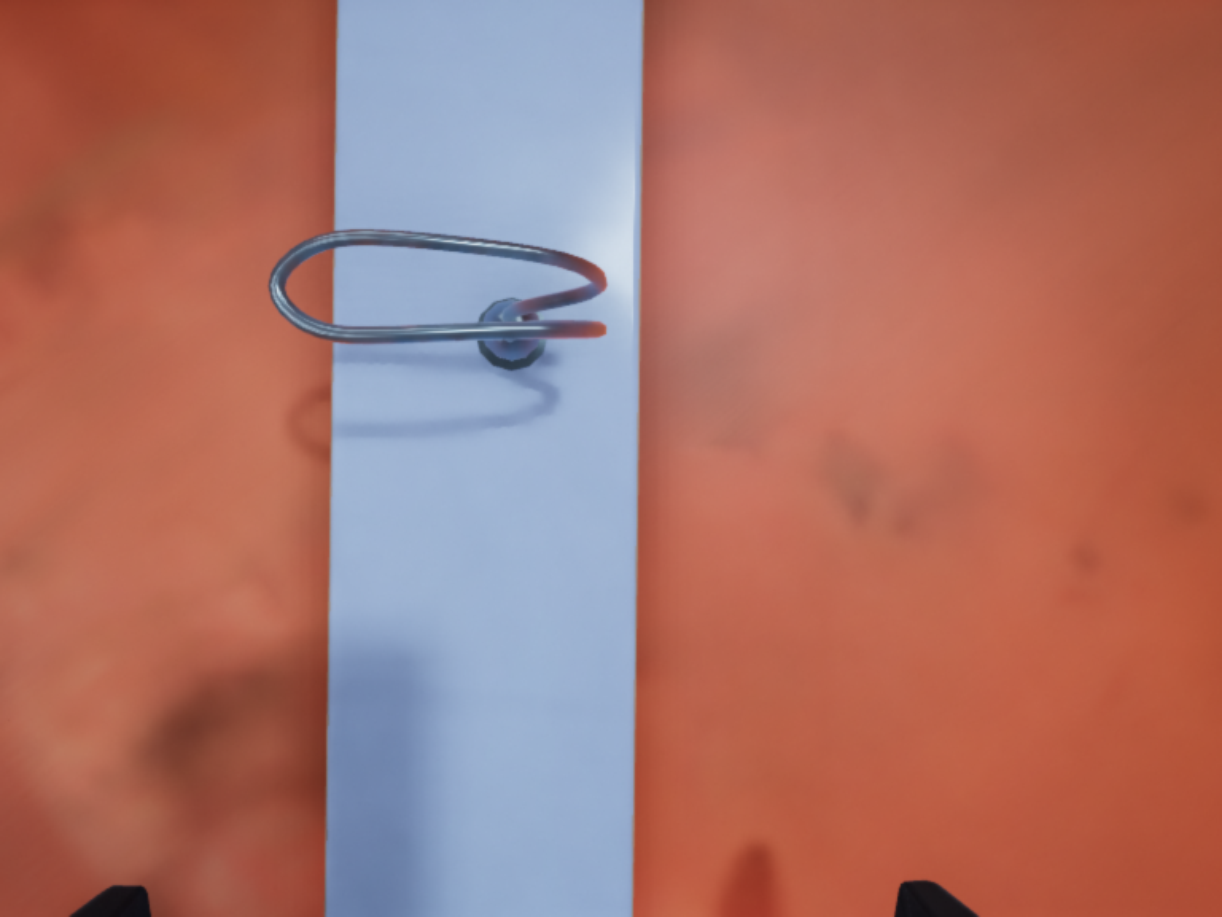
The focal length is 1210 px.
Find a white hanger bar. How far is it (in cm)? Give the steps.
Pixel: (465, 163)
Edges: (331, 456), (637, 460)
Apparent span = √((637 − 331)² + (460 − 456)²) = 306 px
Actual span ≈ 3.4 cm
Depth = focal length × actual span ÷ apparent span = 1210 × 3.4 ÷ 306 = 13.4 cm
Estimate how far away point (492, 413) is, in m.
0.133
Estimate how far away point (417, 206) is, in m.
0.133
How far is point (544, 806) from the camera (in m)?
0.133
